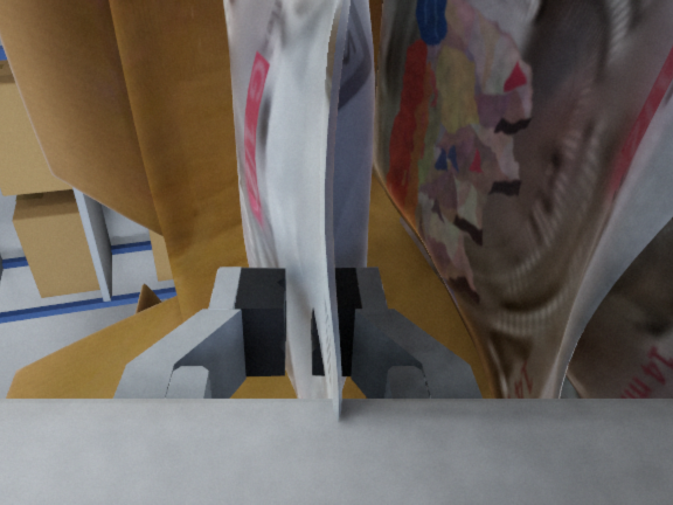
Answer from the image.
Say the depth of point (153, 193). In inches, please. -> 13.5
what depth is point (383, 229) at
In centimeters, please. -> 41.6
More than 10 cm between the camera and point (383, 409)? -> No.
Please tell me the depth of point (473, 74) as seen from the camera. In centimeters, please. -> 19.8
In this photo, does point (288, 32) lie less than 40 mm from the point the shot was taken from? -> No.
